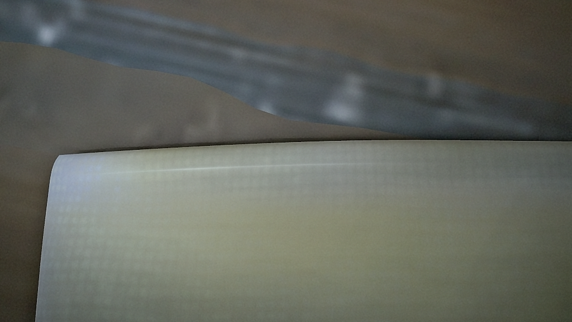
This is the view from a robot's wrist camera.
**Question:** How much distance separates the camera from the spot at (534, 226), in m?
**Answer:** 0.077

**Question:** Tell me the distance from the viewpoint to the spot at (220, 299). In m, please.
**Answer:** 0.076

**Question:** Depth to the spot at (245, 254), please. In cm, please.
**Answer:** 7.8

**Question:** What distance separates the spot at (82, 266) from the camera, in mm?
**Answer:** 80

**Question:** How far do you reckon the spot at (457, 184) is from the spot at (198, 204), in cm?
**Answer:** 3.3

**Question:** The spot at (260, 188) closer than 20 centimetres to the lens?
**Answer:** yes

